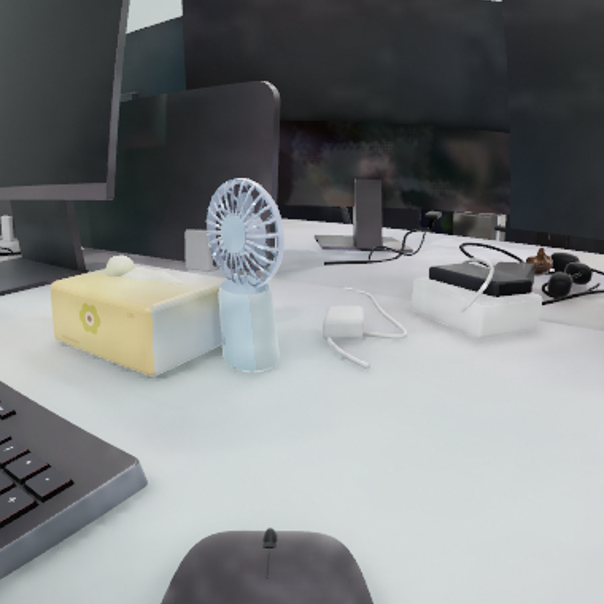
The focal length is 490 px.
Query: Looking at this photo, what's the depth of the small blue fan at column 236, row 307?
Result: 32.9 centimetres
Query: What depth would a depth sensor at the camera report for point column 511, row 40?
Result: 63.3 centimetres
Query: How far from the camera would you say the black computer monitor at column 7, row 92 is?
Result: 54.8 centimetres
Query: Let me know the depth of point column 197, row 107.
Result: 61.1 centimetres
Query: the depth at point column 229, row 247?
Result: 32.6 centimetres
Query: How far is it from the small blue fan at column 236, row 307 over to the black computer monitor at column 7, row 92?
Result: 51.5 centimetres
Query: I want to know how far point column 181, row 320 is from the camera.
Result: 34.0 centimetres
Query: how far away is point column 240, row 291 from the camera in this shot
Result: 33.1 centimetres
